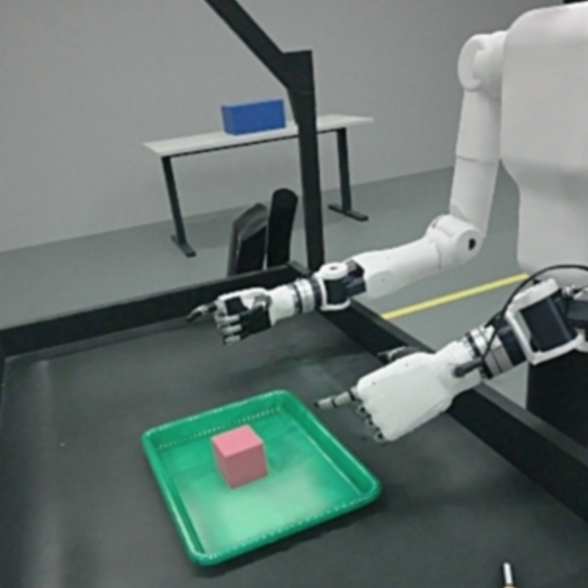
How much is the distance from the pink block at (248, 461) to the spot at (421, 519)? 25.1 cm
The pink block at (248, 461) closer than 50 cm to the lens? No
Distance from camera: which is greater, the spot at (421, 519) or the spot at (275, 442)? The spot at (275, 442)
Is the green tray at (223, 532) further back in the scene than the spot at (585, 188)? No
